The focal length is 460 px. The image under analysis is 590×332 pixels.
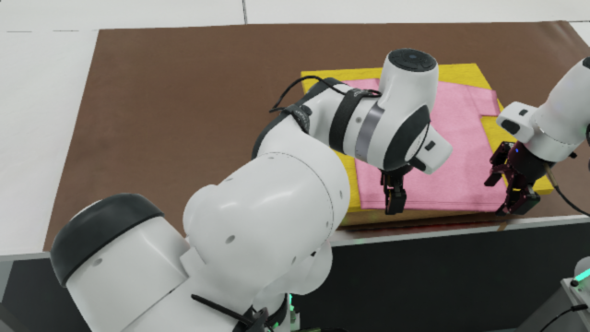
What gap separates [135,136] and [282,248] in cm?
89.4

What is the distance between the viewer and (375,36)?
59.34 inches

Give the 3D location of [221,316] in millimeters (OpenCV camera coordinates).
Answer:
(-61, 125, 378)

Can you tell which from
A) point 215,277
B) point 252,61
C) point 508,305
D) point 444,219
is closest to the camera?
point 215,277

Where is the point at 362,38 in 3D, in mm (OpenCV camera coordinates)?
(222, -419, 1498)

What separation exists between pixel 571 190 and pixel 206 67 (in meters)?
1.037

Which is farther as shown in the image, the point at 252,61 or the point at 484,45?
the point at 484,45

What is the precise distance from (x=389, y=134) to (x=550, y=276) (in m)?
1.576

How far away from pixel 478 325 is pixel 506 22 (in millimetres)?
1092

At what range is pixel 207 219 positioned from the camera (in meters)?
0.374

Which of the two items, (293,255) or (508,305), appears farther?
(508,305)

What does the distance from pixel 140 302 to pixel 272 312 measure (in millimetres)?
516

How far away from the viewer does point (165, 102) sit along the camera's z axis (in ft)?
4.110

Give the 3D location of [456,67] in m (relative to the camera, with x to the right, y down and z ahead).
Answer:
(0.445, -0.270, 1.255)

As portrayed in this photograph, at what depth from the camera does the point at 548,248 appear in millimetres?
1902

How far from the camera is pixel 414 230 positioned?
1035mm

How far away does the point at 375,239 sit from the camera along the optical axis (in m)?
1.025

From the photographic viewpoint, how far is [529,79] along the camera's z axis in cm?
140.9

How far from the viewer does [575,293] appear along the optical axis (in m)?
1.063

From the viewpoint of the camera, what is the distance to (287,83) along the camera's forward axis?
133.4cm

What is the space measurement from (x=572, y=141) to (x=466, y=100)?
44.6cm

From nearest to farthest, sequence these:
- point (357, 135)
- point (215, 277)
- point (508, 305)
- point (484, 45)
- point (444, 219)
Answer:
point (215, 277) → point (357, 135) → point (444, 219) → point (484, 45) → point (508, 305)
